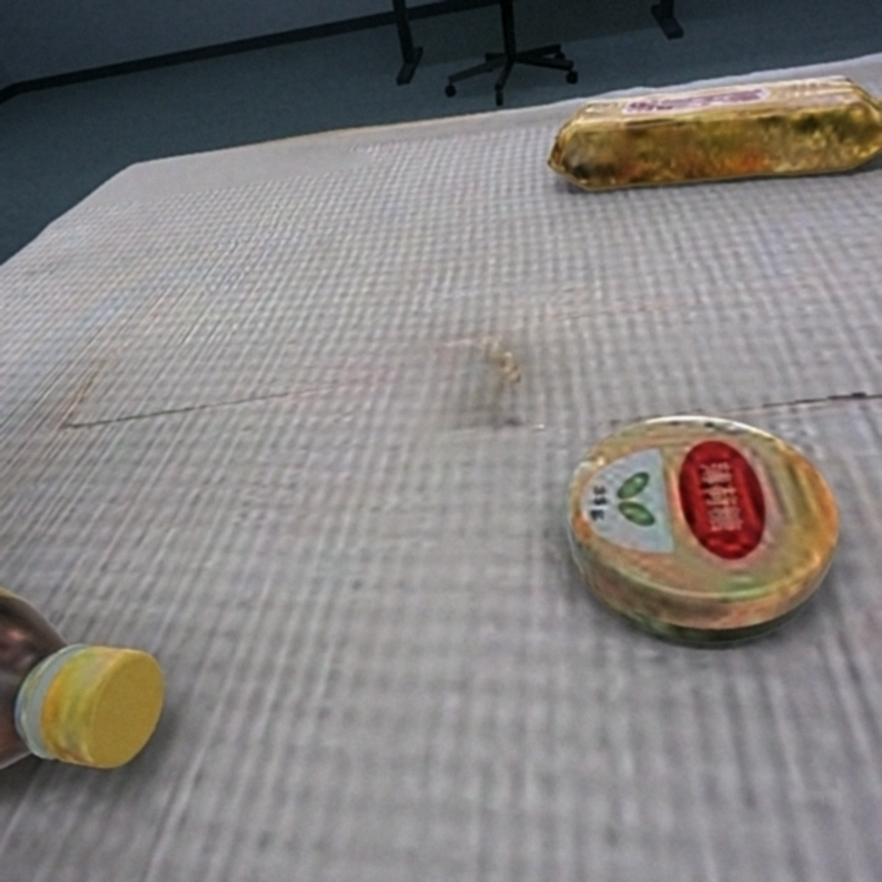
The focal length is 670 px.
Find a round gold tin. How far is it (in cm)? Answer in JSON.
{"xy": [703, 510], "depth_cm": 20.4}
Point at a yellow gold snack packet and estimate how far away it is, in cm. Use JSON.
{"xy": [783, 131], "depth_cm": 38.6}
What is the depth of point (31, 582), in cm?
26.5
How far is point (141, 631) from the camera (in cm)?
23.7
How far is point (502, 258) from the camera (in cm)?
39.3
